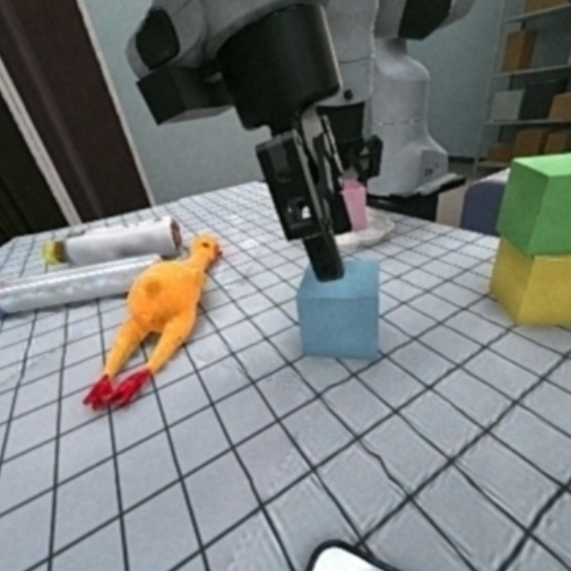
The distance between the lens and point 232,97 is 8.2 inches.
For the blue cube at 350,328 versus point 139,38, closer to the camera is point 139,38.
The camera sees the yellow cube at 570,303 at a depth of 10.6 inches.
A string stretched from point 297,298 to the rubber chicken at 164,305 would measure 6.0 inches.
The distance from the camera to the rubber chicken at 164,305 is 13.1 inches.
